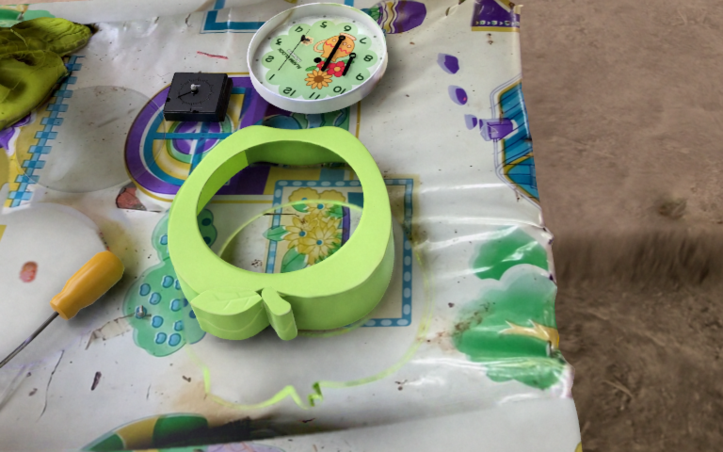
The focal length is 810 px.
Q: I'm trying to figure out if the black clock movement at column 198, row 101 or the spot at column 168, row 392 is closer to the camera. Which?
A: spot at column 168, row 392
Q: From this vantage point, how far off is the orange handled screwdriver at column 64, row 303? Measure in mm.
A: 550
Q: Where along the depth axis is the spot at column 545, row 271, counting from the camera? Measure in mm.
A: 566
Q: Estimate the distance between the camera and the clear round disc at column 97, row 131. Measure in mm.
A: 676
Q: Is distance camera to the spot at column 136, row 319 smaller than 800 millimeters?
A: Yes
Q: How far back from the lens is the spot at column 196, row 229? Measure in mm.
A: 559
